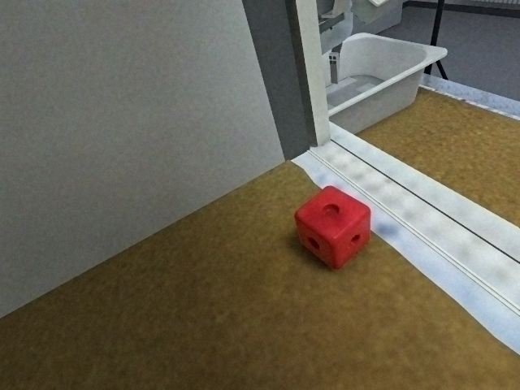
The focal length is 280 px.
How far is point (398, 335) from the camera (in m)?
0.141
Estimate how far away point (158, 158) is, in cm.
20.4
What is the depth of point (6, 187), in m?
0.171
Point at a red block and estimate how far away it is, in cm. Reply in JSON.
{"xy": [322, 224], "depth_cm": 15.9}
